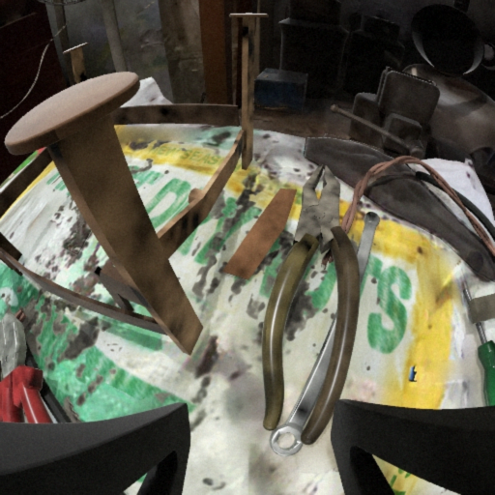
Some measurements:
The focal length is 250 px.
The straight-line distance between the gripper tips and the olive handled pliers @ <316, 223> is 148 millimetres.
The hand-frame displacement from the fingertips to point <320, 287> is 46 millimetres to the right, 29 millimetres up and 110 millimetres forward.
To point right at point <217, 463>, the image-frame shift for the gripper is down.
